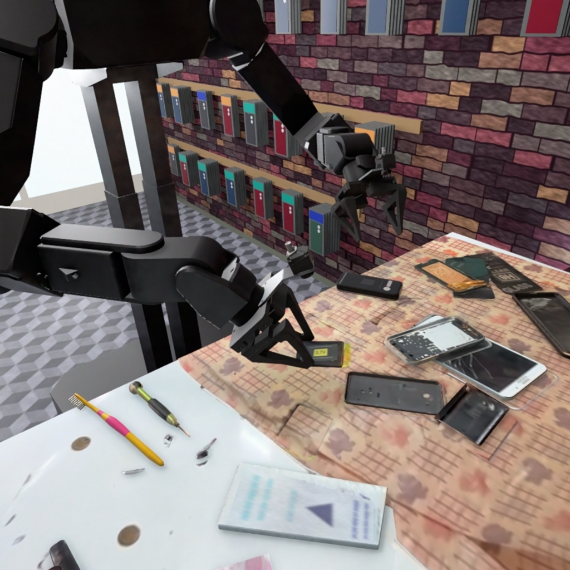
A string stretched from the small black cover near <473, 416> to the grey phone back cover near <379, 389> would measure 12.5cm.
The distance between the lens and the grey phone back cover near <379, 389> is 64.7cm.
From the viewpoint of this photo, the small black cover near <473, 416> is 59.9cm away.
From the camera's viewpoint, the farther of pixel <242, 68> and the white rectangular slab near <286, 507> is pixel <242, 68>.
